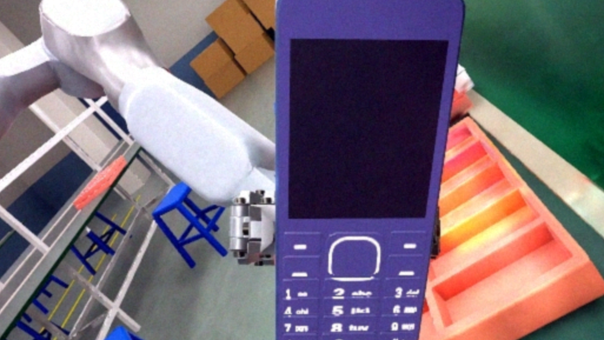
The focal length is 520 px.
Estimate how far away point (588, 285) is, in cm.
48.0
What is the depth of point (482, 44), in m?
1.15
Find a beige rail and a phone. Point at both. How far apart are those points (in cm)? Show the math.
Beige rail: at (601, 214), depth ≈ 55.4 cm
Phone: at (364, 66), depth ≈ 15.4 cm
Difference across the image ≈ 31.1 cm
Depth difference = 55.4 − 15.4 = 40.0 cm
Total distance = √(difference across the image² + depth difference²) = √(31.1² + 40.0²) = 50.7 cm
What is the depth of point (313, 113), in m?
0.16
